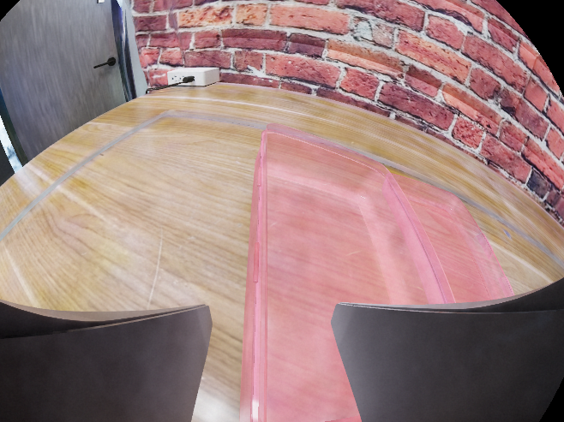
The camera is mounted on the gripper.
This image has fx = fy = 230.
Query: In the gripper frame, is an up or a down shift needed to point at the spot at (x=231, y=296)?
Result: Down.
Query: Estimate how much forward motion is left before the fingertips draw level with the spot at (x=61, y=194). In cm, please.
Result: 15.3 centimeters.
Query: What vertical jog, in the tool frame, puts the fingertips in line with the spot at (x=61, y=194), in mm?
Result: Up: 11 millimeters.
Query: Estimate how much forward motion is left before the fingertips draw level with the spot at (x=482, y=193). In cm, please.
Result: 20.3 centimeters.
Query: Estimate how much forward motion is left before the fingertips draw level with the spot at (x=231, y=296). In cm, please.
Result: 4.8 centimeters.
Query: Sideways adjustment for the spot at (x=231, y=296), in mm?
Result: Left: 23 millimeters.
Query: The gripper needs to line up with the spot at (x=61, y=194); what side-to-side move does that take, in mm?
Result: Left: 254 millimeters.
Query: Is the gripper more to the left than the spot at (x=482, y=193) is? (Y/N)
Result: Y.
